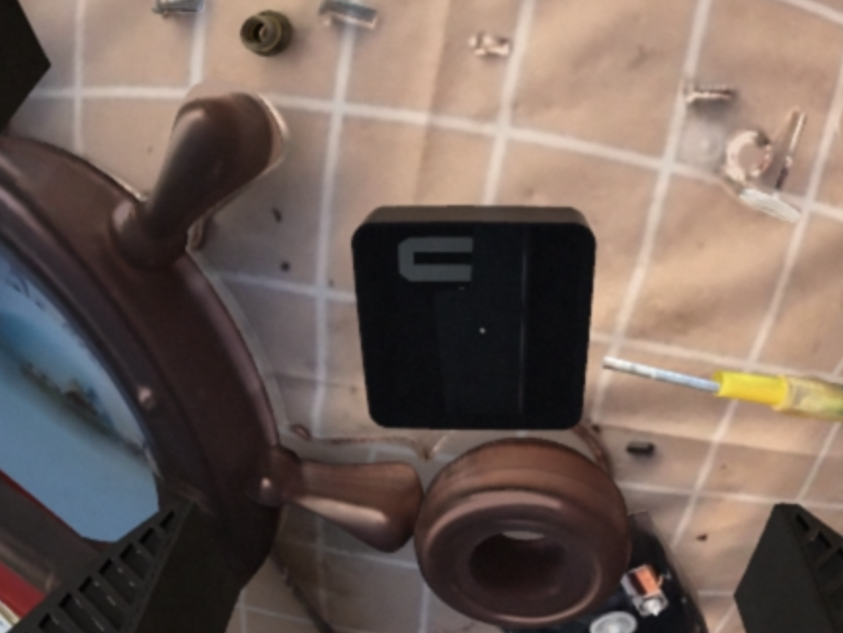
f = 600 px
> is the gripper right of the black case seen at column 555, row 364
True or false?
False
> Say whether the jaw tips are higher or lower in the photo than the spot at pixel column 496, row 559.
In the photo, the jaw tips appear higher than the spot at pixel column 496, row 559.
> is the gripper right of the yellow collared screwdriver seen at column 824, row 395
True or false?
False
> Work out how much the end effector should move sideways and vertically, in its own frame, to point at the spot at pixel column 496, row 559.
You'd move 0.1in right and 2.2in down.
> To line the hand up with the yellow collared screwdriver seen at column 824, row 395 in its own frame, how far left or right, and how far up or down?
You'd move 3.8in right and 0.4in down.
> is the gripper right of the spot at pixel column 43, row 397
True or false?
True
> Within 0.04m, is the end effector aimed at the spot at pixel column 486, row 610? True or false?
False
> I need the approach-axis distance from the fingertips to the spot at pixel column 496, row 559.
That'd be 0.9in.
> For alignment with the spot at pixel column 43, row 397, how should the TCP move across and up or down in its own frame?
It's 5.9in left and 0.6in down in the gripper's frame.
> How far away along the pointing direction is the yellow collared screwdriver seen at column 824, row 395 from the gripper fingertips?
About 1.6in along the axis.
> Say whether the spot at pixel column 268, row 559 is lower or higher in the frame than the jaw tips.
The spot at pixel column 268, row 559 is lower in the frame.
